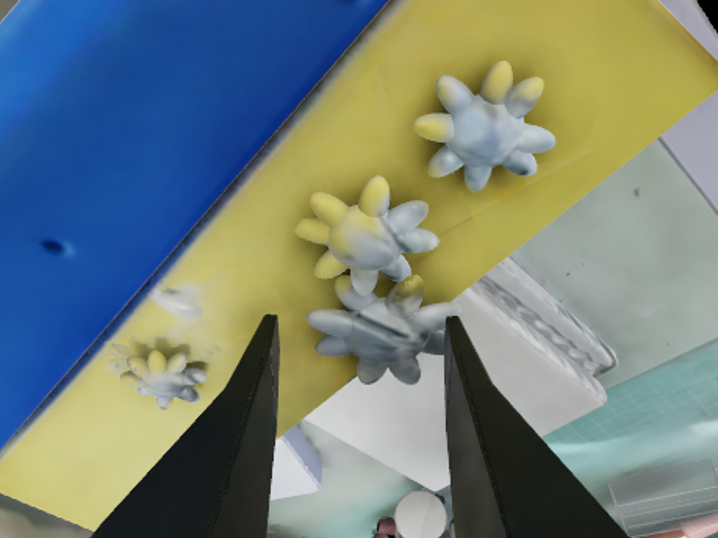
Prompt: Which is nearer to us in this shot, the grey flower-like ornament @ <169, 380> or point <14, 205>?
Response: Point <14, 205>.

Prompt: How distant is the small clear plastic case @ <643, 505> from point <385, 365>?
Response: 9.1 in.

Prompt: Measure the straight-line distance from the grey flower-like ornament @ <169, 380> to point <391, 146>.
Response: 3.6 in.

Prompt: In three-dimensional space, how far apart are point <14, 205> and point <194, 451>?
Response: 2.8 in.

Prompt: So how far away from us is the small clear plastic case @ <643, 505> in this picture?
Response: 12.7 in.

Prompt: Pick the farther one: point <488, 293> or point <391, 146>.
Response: Point <488, 293>.

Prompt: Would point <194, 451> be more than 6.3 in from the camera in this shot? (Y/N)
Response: N.

